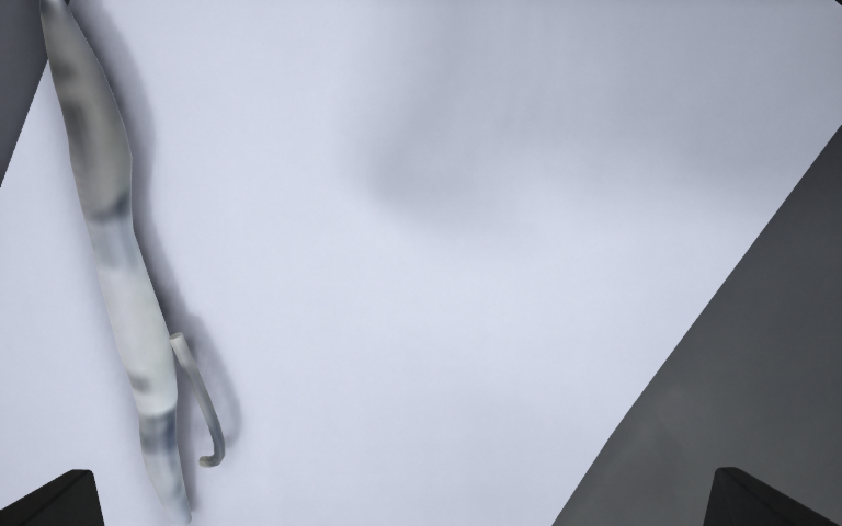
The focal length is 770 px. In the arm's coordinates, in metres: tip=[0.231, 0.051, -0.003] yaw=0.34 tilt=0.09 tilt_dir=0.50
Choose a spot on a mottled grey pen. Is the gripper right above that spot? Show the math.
Mottled grey pen: at (111, 236)
Where the gripper would land: (376, 266)
Offset right in the picture ≈ -0.059 m
Offset up in the picture ≈ 0.013 m
Picture right, in the arm's axes = (cos(yaw), sin(yaw)) = (cos(0.34), sin(0.34)) = (0.943, 0.333)
Picture up, in the arm's axes = (-sin(yaw), cos(yaw)) = (-0.333, 0.943)
Move = offset right · picture right + offset up · picture up = -0.059 · (0.943, 0.333) + 0.013 · (-0.333, 0.943) = (-0.060, -0.007) m
Goal = tip + move = (0.231, 0.051) + (-0.060, -0.007) = (0.171, 0.044) m
Distance to move = √((-0.060)² + (-0.007)²) = 0.060 m
Lined up (within 0.02 m)? 0.060 ≥ 0.02, so no
